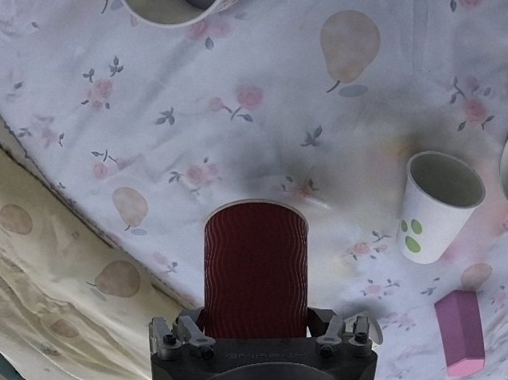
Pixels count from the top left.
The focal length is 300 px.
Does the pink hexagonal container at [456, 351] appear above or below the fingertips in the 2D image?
below
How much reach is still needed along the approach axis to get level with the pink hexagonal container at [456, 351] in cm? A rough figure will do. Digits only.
4
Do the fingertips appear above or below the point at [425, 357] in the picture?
above
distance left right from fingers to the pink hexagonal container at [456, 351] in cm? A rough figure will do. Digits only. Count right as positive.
+24
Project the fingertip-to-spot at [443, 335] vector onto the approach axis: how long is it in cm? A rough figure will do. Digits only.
7
